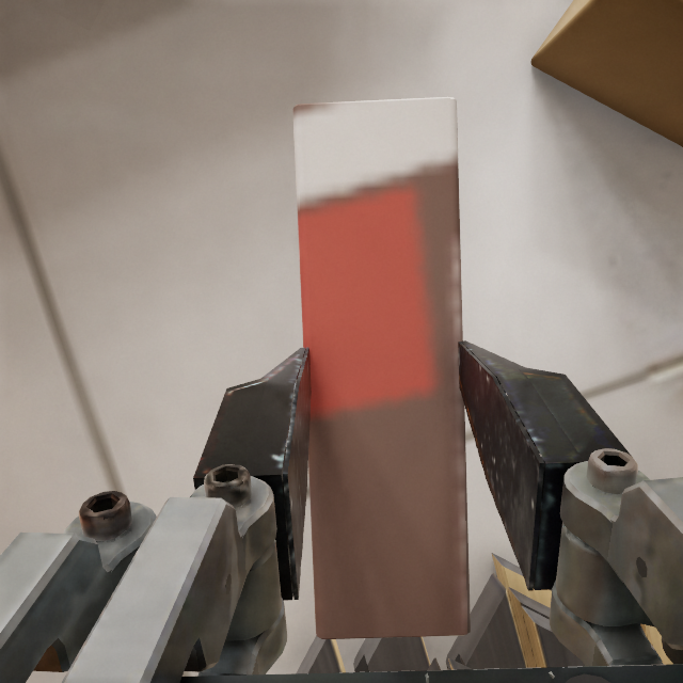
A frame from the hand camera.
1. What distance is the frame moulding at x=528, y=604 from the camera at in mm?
I'd estimate 216 millimeters.
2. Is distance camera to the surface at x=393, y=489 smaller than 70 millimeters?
no
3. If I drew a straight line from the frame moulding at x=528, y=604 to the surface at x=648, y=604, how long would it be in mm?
I get 173 millimeters.
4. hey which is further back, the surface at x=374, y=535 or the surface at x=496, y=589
The surface at x=496, y=589, I'd say.
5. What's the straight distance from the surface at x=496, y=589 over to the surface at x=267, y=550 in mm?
My estimate is 165 millimeters.
